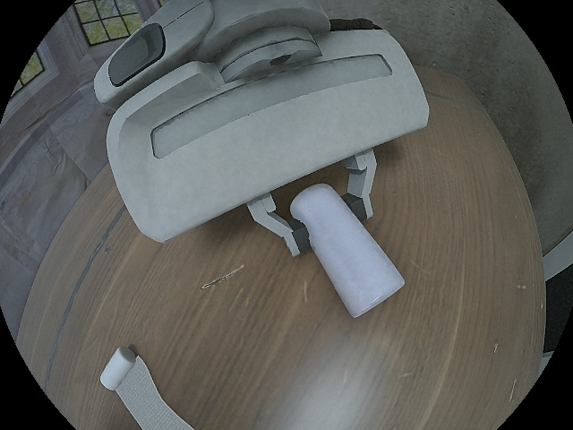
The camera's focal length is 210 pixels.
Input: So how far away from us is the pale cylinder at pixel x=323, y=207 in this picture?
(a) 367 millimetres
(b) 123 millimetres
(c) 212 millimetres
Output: b
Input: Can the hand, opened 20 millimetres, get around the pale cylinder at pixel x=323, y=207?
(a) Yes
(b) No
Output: b
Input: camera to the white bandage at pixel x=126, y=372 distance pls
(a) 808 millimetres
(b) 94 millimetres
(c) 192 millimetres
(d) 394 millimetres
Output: b
